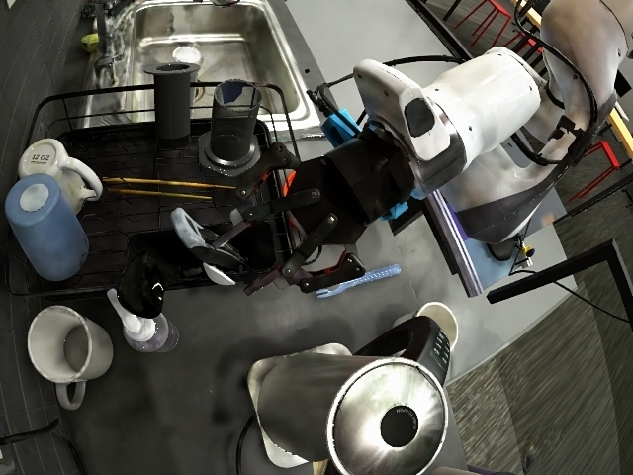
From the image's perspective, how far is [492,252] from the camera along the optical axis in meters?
0.773

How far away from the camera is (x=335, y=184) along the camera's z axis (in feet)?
0.890

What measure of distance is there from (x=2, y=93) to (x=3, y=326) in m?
0.300

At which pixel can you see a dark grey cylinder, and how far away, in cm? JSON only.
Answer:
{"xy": [235, 142], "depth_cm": 43.0}

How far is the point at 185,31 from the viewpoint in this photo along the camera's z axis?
78.0 cm

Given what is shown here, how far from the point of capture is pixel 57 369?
290mm

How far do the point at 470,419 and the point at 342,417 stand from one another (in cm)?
166.8

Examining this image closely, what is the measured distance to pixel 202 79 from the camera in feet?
2.519

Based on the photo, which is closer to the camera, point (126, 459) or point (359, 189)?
point (359, 189)

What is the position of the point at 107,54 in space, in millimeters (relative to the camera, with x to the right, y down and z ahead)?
(-447, -390, 516)

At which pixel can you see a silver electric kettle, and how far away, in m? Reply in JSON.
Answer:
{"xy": [368, 389], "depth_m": 0.234}

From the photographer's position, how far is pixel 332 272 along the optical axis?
27.7cm

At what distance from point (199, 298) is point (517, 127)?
0.451 metres

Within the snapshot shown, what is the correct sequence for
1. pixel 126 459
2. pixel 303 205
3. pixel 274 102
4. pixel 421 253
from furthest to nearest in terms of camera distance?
pixel 421 253 > pixel 274 102 > pixel 126 459 > pixel 303 205

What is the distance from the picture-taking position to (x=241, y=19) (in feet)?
2.669

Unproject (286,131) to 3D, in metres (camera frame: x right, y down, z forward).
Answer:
(-0.059, -0.209, 0.613)

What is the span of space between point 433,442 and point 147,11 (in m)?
1.074

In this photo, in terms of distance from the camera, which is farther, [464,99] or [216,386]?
[216,386]

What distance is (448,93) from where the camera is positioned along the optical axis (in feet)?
0.790

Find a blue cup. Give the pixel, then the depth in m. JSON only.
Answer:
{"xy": [62, 237], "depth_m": 0.288}
